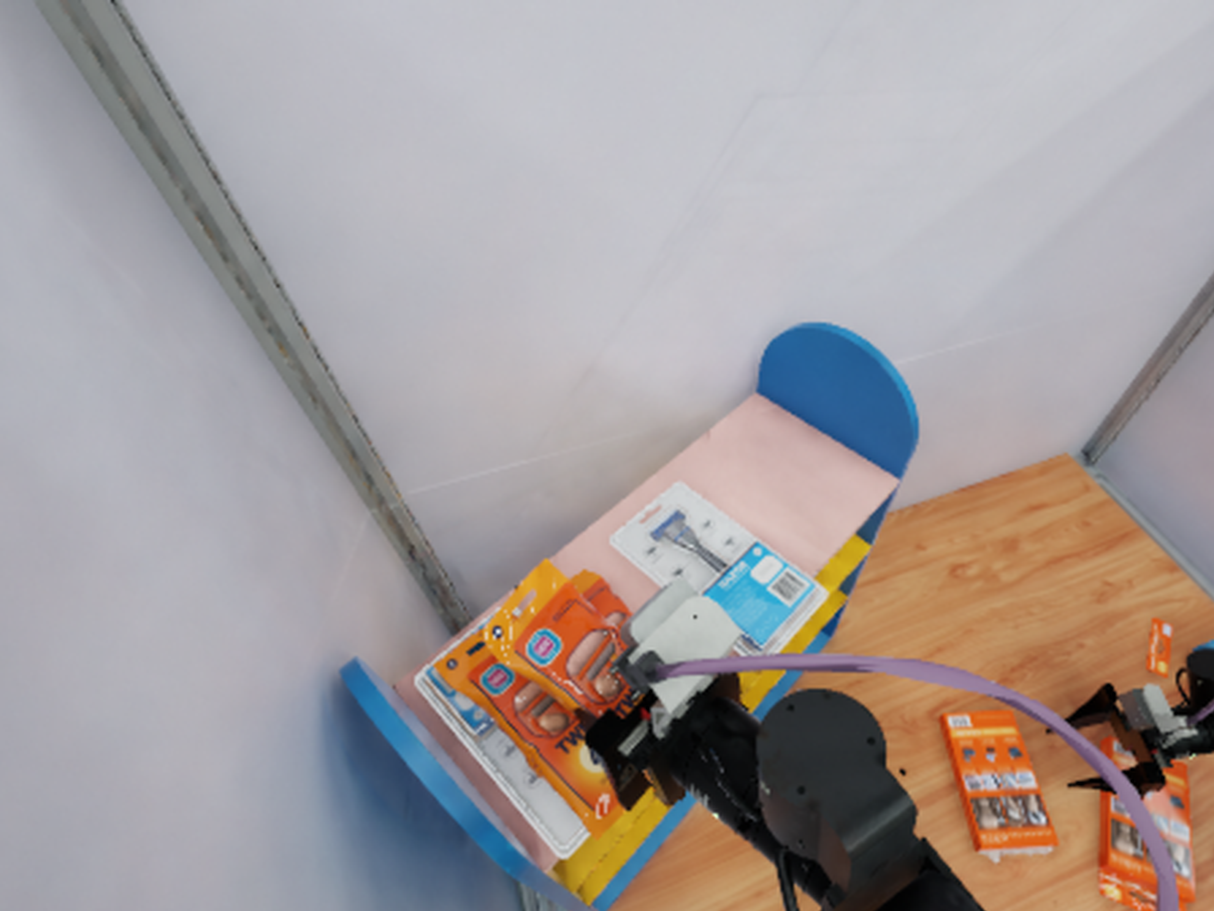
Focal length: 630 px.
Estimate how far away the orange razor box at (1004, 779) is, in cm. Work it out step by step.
Real size ≈ 11.0 cm
Endpoints: (959, 793), (1033, 772)
Size in pixels = sqrt((1033 - 959)^2 + (793 - 772)^2) = 77 px
Depth = focal length * real size / size in pixels = 630 * 11.0 / 77 = 90.0 cm
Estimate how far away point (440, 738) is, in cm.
50.0
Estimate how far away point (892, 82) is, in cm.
53.0
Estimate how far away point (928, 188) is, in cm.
62.7
